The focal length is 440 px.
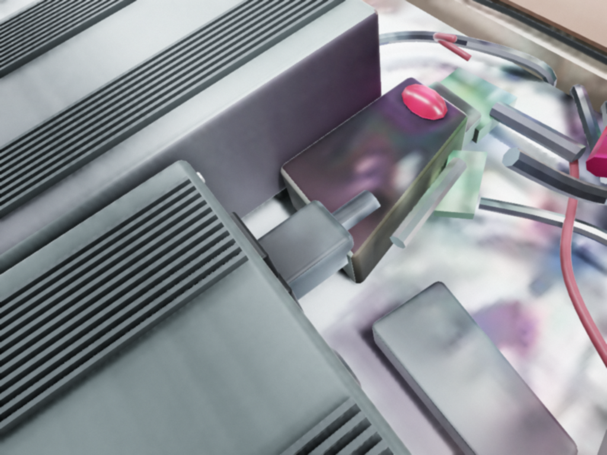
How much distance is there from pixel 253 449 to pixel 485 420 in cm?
7.2

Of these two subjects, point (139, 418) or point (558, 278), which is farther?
point (558, 278)

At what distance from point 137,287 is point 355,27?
0.109 m

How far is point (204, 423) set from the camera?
3.72 inches

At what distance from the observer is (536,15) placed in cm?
20.2

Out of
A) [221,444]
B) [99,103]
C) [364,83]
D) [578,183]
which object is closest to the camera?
[221,444]

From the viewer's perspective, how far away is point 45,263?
0.406 ft

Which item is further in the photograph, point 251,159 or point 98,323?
point 251,159

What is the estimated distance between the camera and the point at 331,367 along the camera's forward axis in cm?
9.6

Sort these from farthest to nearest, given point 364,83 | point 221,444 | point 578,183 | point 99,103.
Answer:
point 364,83, point 99,103, point 578,183, point 221,444

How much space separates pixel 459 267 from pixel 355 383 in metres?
0.088

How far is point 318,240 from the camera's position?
146 millimetres

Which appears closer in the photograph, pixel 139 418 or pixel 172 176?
pixel 139 418

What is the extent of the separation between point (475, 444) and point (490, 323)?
0.146ft

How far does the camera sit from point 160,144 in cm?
13.7

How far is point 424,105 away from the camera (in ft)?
0.558

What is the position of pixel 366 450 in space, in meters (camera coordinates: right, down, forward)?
(0.012, 0.043, 0.086)

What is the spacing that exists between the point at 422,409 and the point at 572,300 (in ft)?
0.187

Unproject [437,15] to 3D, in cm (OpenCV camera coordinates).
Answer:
(7.4, -11.8, 24.6)

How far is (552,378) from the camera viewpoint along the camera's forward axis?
142 millimetres

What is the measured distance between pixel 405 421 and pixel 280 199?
102 millimetres

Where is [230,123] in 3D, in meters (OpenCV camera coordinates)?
(-0.024, -0.034, 0.145)

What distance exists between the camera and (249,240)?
12.6 cm
